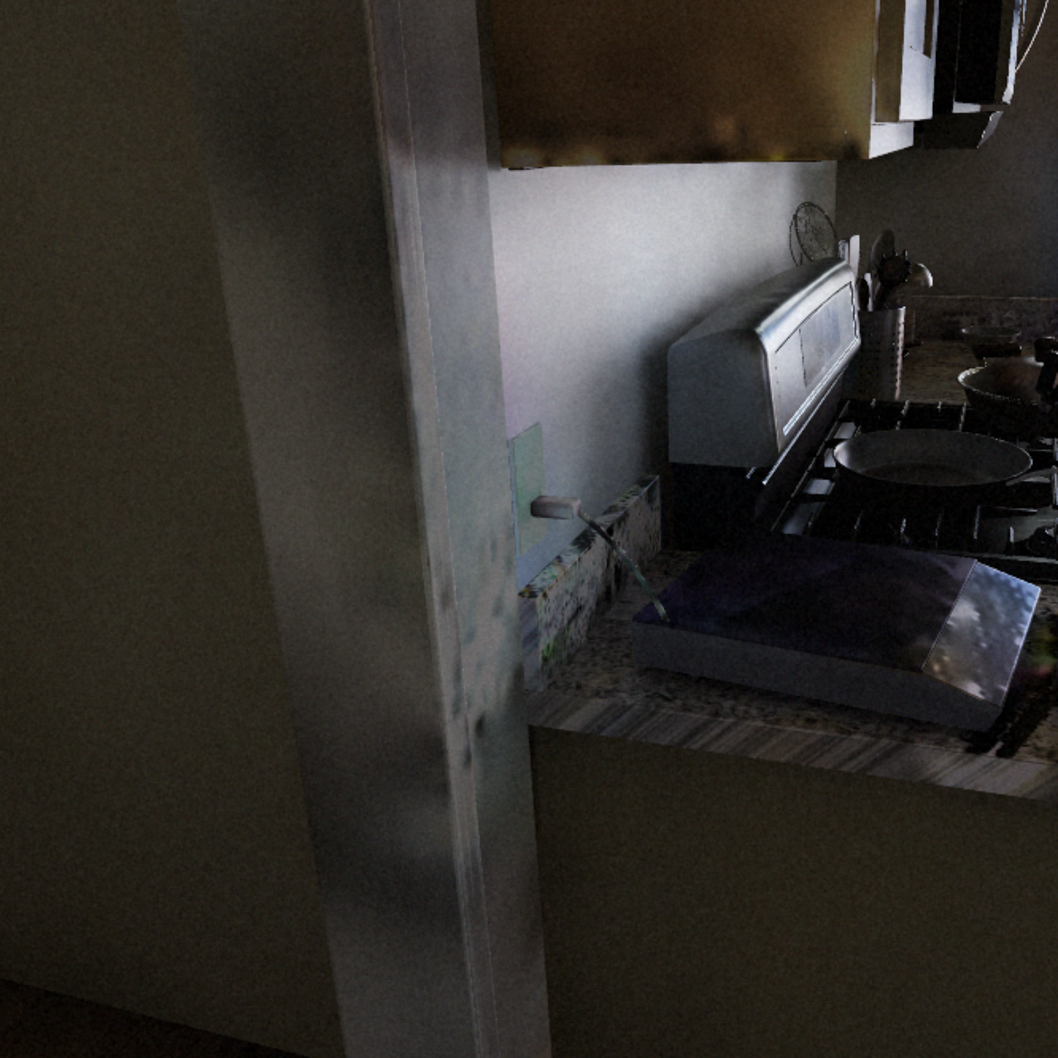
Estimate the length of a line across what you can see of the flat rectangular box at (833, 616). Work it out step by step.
Actual span ≈ 35.8 cm
Endpoints: (669, 584), (1021, 653)
Span in pixels = √((1021 - 669)² + (653 - 584)²) = 359 px
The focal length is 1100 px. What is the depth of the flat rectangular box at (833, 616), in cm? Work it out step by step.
Distance from the camera = focal length × actual span / span in pixels = 1100 × 35.8 / 359 = 109.7 cm
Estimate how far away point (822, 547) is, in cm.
126.3
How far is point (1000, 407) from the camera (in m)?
1.707
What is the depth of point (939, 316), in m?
2.681
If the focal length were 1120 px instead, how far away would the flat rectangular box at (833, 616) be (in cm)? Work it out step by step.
Distance from the camera = focal length × actual span / span in pixels = 1120 × 35.8 / 359 = 111.7 cm
